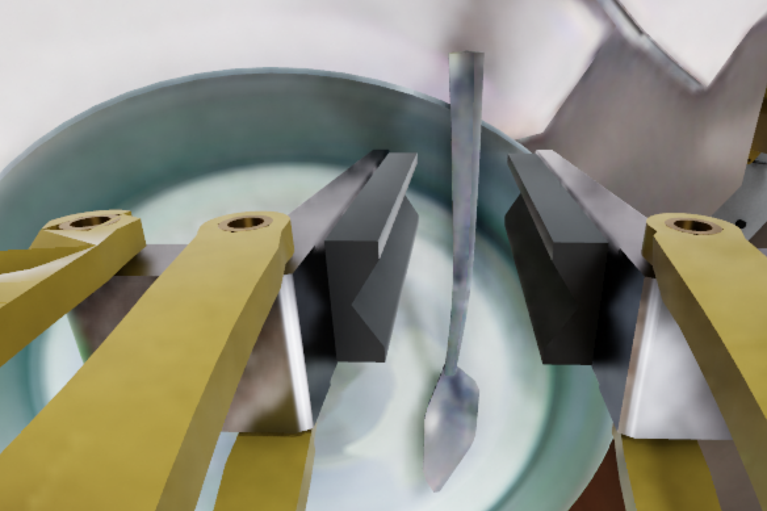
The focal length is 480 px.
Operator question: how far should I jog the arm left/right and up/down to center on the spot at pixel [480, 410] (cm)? Shift 1.0 cm right and 11.5 cm down.
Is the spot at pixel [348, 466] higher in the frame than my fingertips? No.
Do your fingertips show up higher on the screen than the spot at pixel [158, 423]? Yes.
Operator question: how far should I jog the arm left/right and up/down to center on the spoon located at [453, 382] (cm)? Shift 0.2 cm left and 9.6 cm down.
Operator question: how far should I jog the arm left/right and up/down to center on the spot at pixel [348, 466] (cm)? Shift 5.1 cm left and 14.2 cm down.
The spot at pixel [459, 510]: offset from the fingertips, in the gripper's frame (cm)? You'd move 0.1 cm right, 17.1 cm down and 4.2 cm forward.
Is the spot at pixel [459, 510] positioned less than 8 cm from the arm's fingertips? no
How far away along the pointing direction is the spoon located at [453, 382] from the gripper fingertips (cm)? 4.3 cm along the approach axis.
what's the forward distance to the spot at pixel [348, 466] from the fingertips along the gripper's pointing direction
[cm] 4.0 cm in the pointing direction.
